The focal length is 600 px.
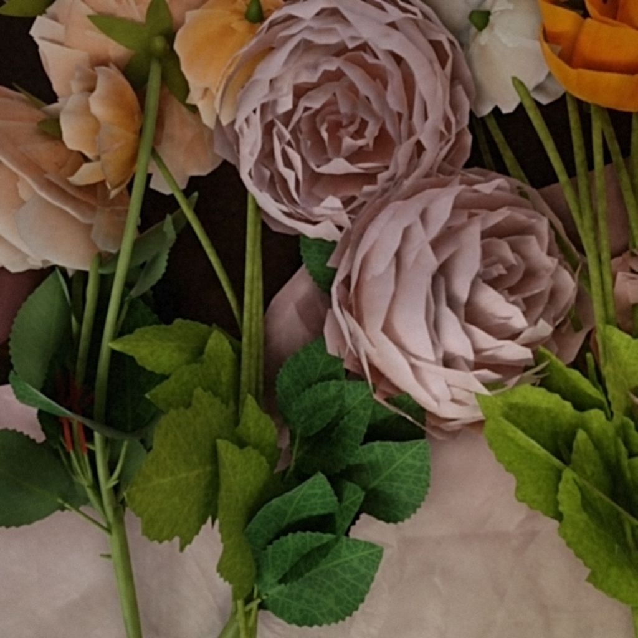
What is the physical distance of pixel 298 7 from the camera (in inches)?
7.48

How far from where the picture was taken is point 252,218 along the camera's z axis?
21.6cm

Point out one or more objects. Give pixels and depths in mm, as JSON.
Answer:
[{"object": "pale pink peony spray", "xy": [446, 237], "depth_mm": 183}, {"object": "peach poppy spray", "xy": [191, 446], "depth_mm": 159}]

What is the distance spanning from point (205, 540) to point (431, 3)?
0.730 feet

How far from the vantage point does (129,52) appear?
0.22 metres

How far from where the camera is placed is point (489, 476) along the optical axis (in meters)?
0.22

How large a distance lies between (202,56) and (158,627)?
0.746 feet

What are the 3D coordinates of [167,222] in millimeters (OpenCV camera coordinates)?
(-62, -39, 244)

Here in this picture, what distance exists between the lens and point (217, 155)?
254 millimetres

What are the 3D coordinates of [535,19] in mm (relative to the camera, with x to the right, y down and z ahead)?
(67, -93, 185)

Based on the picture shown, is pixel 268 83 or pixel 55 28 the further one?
pixel 55 28

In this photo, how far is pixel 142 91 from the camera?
0.23 meters

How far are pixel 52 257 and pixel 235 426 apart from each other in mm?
100

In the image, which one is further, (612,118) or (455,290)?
(612,118)

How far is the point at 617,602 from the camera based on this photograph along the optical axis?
0.20 m

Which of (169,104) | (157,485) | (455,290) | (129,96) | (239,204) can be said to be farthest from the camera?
(239,204)

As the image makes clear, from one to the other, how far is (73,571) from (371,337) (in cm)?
18.6

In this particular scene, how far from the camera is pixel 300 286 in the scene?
0.24 meters
